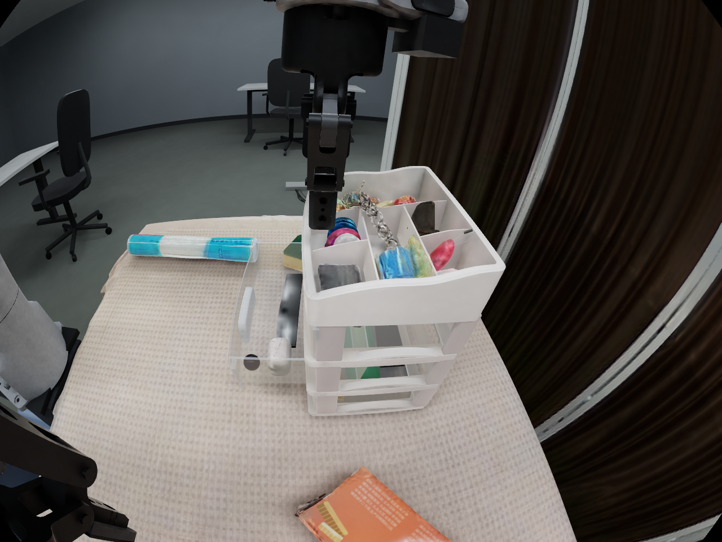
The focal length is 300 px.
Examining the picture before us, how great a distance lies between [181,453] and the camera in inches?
10.57

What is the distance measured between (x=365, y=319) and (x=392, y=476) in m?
0.21

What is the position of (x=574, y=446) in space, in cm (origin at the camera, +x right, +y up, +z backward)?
(64.7, -53.3, -63.5)

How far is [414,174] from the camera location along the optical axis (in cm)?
37.1

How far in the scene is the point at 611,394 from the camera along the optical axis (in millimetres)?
530

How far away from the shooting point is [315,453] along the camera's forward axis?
30.4 cm

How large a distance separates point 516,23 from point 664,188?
0.51 metres

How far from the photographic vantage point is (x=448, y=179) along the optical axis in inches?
32.94

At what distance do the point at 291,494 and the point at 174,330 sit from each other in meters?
0.30

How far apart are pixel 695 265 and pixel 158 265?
1.08 metres

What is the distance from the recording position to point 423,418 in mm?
356

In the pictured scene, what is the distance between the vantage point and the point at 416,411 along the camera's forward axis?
364 millimetres

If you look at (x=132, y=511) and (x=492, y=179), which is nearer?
(x=132, y=511)

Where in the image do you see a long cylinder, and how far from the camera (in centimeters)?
[225,250], 51.9 centimeters

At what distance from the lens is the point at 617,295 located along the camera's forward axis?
513mm

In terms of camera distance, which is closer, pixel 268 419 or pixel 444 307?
pixel 444 307

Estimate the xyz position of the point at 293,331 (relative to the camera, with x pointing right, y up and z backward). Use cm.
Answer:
(-8.2, -7.3, -35.0)

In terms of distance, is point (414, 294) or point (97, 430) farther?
point (97, 430)
